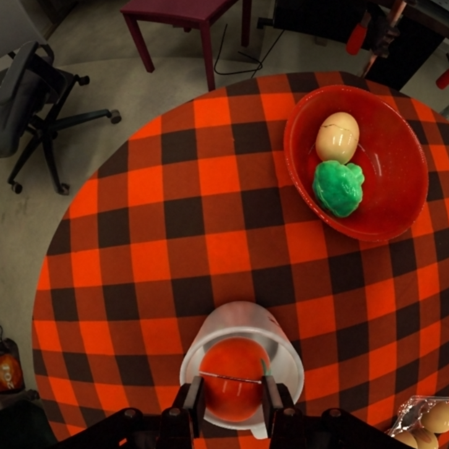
How far must I translate sideways so my jaws align with the broccoli near (334, 193)? Measure in centimetres.
Answer: right by 9.2
How far must I translate sideways so my jaws align with the clear egg carton near (406, 419)? Measure in centimetres.
Answer: right by 23.1
How far must I translate sideways so my jaws align with the beige oval food near (344, 119)? Measure in centimetres.
Answer: right by 11.3
